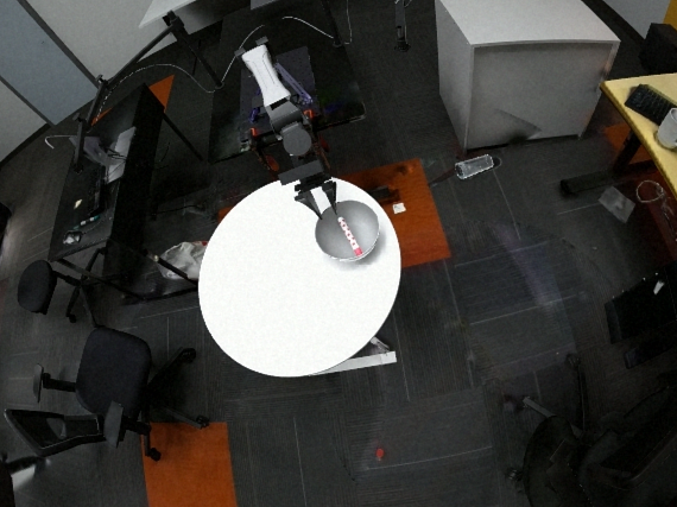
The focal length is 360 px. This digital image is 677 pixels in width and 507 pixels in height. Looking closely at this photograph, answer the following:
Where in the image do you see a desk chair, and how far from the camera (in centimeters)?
(659, 449), 43.0 centimeters

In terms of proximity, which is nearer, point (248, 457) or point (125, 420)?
point (125, 420)

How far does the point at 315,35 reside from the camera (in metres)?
1.366

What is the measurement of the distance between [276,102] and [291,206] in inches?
14.53

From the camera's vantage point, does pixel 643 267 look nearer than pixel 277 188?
No

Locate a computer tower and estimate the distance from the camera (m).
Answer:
(674, 284), 0.849 m

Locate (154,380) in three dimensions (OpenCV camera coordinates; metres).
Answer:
(-0.937, 0.657, 1.575)

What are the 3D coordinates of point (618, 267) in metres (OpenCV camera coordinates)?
(1.398, 0.072, 1.392)

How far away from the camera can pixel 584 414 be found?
1095mm

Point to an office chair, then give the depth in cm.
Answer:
(122,386), 125.4 cm

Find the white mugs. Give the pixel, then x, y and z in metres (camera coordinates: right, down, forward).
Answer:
[676, 119], at (1.174, -0.456, 0.768)

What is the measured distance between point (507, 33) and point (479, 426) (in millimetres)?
1640

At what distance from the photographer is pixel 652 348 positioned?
1170 millimetres

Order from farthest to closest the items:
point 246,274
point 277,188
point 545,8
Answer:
point 545,8 → point 277,188 → point 246,274

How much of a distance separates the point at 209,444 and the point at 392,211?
1518 mm

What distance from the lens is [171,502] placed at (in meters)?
1.436

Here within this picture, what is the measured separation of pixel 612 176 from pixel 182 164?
2742 mm

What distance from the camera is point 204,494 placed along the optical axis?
56.31 inches

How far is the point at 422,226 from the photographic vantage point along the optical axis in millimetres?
1724

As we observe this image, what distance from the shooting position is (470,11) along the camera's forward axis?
124.2 cm

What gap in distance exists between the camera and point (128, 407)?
1.217 metres

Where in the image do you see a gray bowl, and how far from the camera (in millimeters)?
[330, 233], 977 millimeters
